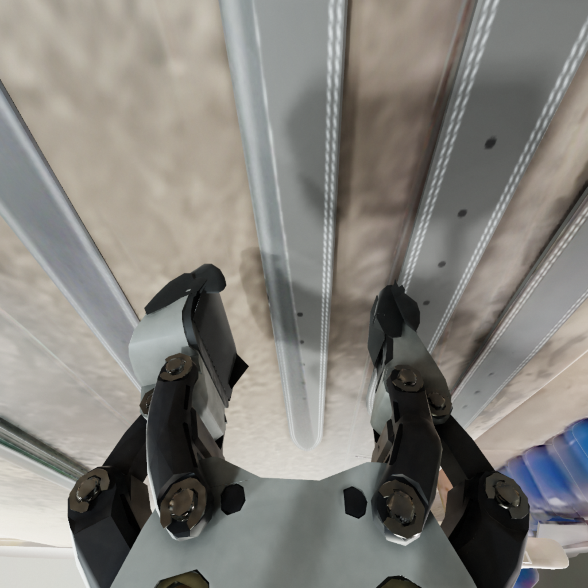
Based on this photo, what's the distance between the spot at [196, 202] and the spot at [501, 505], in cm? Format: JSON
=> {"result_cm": 13.4}
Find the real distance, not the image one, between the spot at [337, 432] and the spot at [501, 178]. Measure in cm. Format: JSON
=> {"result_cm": 26.6}
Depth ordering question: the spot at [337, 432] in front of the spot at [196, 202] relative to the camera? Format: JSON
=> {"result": false}
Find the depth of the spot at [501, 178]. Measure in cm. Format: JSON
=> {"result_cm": 10.2}
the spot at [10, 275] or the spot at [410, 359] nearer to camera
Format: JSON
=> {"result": "spot at [410, 359]"}
